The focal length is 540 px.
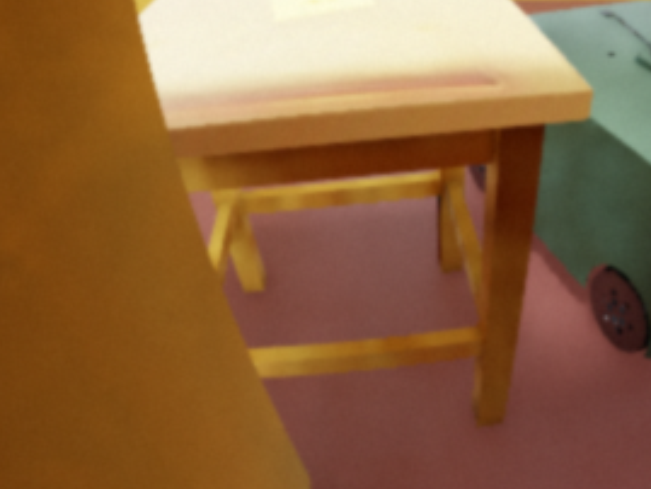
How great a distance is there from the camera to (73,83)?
8.20 inches

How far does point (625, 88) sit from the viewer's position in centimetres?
63.4

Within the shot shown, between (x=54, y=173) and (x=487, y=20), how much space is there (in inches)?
14.79

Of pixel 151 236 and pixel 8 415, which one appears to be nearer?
pixel 8 415

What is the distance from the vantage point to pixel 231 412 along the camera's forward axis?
1.281 feet

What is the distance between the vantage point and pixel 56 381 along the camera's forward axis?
188mm

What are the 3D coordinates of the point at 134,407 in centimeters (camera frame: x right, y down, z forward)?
(-9.4, 8.1, 24.7)

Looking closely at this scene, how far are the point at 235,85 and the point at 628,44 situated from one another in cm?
69.5

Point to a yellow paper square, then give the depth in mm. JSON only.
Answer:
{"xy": [284, 6], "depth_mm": 506}

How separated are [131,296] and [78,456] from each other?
88 mm

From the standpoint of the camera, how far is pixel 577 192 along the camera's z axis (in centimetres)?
67.3

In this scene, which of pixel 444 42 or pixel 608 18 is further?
pixel 608 18

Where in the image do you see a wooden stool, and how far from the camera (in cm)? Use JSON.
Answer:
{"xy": [393, 88], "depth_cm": 34.5}

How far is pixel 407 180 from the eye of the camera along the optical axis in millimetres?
757

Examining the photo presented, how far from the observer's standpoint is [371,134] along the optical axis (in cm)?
33.9

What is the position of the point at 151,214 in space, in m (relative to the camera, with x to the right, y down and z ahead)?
(-0.096, -0.014, 0.289)

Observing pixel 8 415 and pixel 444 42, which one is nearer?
pixel 8 415

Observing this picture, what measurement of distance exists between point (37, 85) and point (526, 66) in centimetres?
31.1

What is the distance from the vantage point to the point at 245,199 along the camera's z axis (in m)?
0.78
